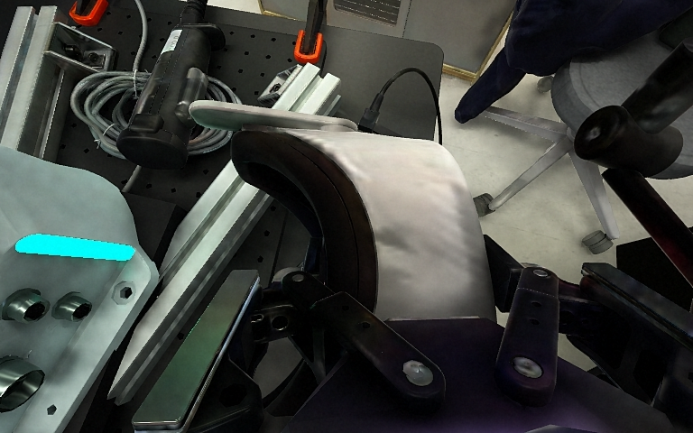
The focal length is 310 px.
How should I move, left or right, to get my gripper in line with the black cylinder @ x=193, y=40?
Left
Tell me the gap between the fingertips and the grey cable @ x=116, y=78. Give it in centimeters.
32.9 cm
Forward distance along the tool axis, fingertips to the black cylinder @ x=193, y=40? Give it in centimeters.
20.6 cm
